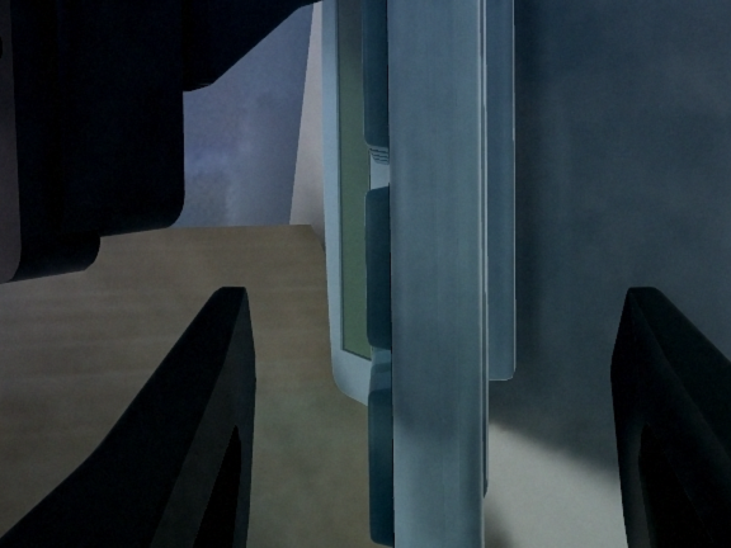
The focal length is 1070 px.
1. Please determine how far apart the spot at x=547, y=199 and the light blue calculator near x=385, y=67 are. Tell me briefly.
Estimated: 8.2 cm.
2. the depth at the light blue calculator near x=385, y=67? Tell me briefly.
I'd say 11.1 cm.
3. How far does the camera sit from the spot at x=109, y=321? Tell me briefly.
It's roughly 27.8 cm from the lens.
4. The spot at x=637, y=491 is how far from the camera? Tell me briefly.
Depth: 11.0 cm.
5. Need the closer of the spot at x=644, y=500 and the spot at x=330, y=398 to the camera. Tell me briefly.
The spot at x=644, y=500.
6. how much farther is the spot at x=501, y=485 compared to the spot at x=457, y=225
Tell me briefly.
Close to 10.6 cm.
